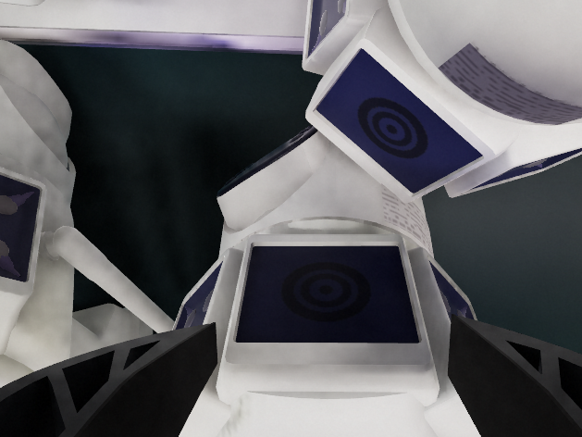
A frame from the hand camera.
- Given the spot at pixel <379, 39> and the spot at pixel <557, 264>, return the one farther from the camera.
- the spot at pixel <557, 264>
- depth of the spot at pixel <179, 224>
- 11.0 in
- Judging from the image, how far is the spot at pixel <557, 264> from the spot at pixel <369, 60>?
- 7.3 in
